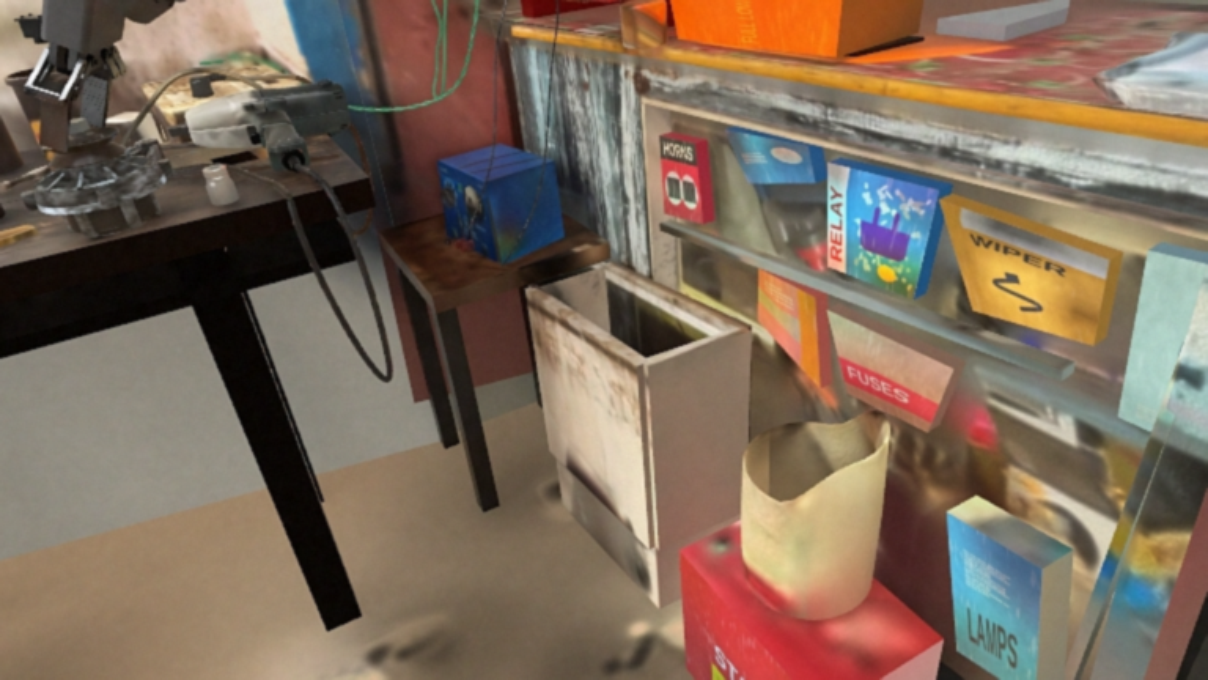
Operator: Roughly how long would you say the cream open container located at [784, 513] is? Answer in a sentence.
Robot: The estimated length of the cream open container located at [784, 513] is 23.3cm.
Operator: The cream open container located at [784, 513] — how wide is it in reality? Answer in a sentence.
Robot: The span of the cream open container located at [784, 513] from edge to edge is 15.8cm.
Operator: closer to camera: the cream open container located at [784, 513] or the stool table located at [433, 280]? Answer in a sentence.
Robot: Depth-wise, of the cream open container located at [784, 513] and the stool table located at [433, 280], the nearer is the cream open container.
Operator: Identify whichever of the dark grey power cord located at [384, 334] and the light blue white sheet located at [1166, 71] lies farther from the camera. Answer in a sentence.
Robot: Out of the dark grey power cord located at [384, 334] and the light blue white sheet located at [1166, 71], the one further from the camera is the dark grey power cord.
